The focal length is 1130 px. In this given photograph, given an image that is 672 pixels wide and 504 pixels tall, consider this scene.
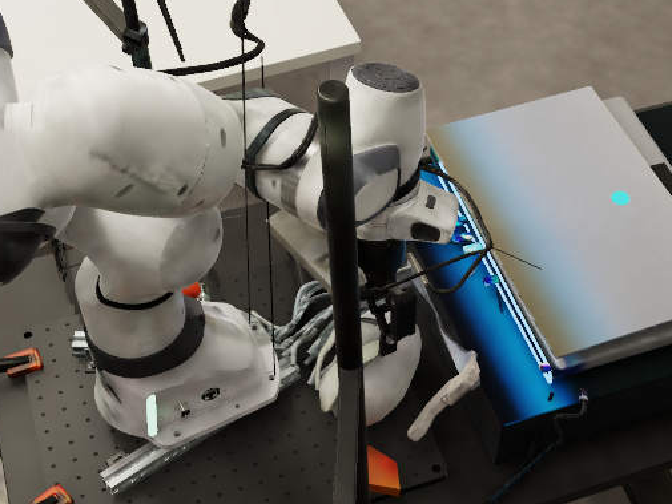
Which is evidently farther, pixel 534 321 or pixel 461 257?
pixel 534 321

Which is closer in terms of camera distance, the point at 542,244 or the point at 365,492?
the point at 365,492

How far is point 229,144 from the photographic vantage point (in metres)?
0.867

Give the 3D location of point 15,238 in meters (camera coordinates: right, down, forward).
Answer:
(-0.217, -0.009, 0.775)

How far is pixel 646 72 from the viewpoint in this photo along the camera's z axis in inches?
114.42

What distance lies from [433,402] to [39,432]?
483 mm

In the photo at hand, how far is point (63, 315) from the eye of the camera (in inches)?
59.66

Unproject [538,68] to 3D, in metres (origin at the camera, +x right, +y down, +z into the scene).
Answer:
(0.526, -0.476, 2.923)

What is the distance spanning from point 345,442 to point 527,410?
16.28 inches

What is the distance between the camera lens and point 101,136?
0.768 metres

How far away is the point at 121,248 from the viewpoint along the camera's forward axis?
1059mm

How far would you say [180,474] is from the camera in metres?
1.345

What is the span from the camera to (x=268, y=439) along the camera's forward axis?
1372 millimetres

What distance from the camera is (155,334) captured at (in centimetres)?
122.1

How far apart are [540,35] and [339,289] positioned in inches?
89.11

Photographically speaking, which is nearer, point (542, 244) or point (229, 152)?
point (229, 152)

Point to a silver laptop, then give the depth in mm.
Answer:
[588, 164], 1482 mm

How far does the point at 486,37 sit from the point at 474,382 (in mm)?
1877
